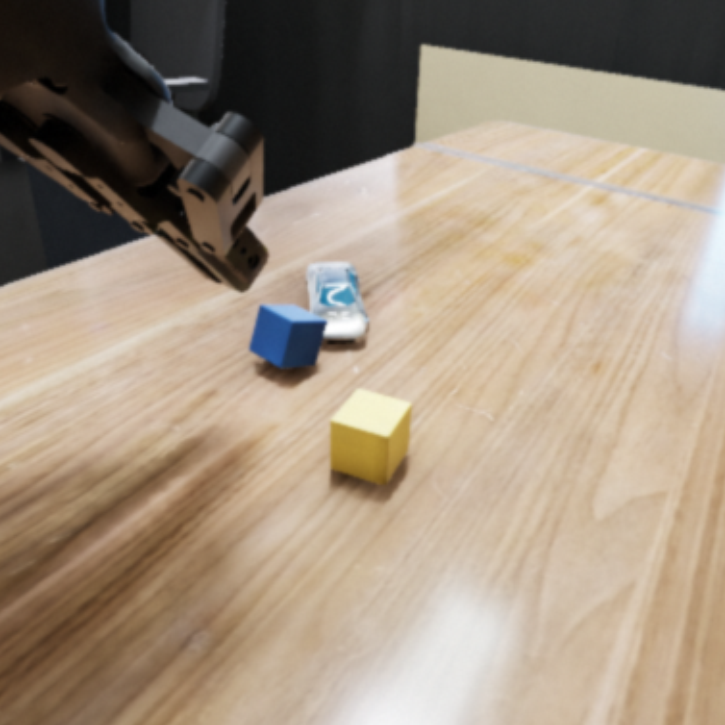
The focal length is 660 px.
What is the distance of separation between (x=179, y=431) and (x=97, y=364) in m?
0.08

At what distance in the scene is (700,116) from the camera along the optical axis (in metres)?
1.70

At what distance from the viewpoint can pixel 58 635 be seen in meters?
0.23

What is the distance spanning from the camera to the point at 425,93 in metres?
2.15

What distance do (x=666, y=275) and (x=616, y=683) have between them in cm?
34.5

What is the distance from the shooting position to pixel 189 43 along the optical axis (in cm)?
213.2

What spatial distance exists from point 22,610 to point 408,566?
125 mm

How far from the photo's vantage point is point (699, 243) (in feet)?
1.74

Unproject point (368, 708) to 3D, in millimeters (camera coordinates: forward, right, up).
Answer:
(204, 4, -100)

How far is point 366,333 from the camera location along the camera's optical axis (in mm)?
384

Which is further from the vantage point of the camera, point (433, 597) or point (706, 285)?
point (706, 285)

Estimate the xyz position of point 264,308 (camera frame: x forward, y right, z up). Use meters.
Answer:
(0.344, -0.047, 0.029)

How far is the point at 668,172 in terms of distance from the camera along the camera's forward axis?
28.33 inches

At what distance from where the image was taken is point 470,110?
2.09 meters

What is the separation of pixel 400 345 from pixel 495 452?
10.1cm
